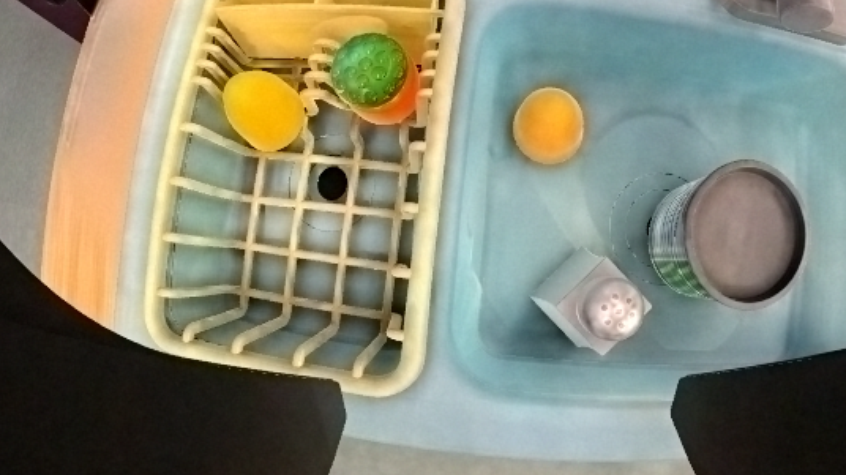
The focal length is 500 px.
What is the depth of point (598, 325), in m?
0.176
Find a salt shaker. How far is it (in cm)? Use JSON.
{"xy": [576, 294], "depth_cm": 19.6}
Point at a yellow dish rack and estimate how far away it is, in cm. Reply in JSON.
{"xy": [284, 10], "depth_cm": 20.7}
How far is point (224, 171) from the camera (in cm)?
23.9
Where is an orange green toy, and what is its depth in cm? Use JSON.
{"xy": [362, 71], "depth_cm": 19.4}
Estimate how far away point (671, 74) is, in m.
0.255
